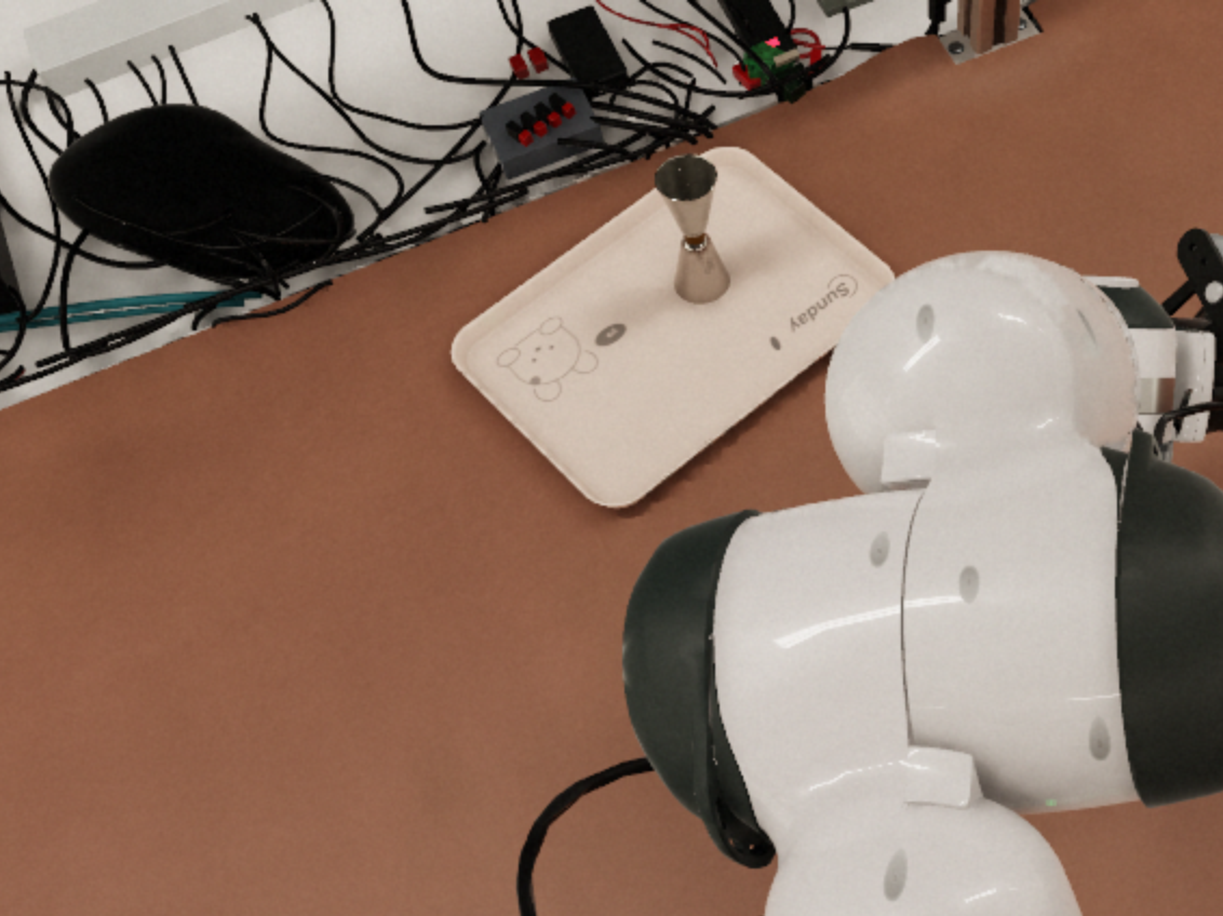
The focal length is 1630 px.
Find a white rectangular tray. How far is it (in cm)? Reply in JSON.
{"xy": [608, 364], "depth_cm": 128.0}
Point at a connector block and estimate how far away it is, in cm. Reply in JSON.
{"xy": [513, 135], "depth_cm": 136.6}
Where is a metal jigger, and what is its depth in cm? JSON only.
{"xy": [686, 195], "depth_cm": 124.2}
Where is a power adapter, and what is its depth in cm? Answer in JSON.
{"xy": [595, 44], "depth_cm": 142.3}
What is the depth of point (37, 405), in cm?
130.6
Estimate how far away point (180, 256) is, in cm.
135.1
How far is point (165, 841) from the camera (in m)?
1.13
